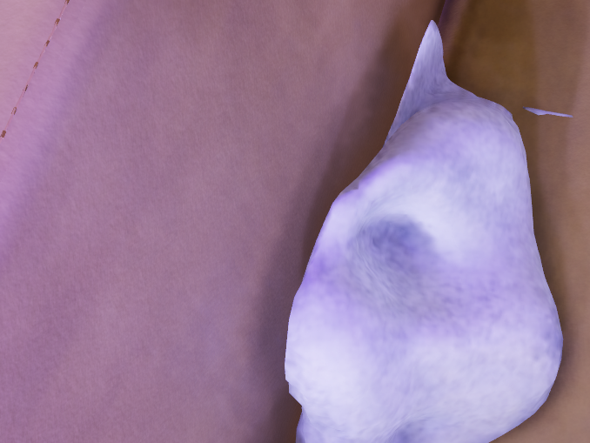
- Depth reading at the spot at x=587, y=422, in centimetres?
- 39.9 cm
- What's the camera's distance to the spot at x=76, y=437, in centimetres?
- 25.5 cm
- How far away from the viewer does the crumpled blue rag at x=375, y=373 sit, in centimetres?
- 35.3 cm
